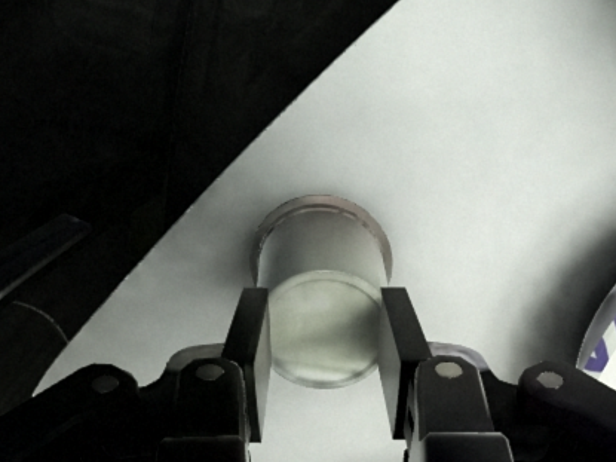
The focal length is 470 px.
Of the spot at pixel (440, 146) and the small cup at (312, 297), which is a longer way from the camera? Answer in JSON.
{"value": "spot at pixel (440, 146)"}
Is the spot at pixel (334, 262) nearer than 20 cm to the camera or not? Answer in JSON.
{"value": true}
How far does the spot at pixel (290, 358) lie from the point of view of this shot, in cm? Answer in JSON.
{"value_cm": 12.4}
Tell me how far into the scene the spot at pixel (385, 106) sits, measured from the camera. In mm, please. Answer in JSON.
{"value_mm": 145}
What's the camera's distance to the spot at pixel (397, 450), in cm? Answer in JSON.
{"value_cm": 19.3}
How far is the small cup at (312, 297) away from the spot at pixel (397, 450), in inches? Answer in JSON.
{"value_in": 4.6}
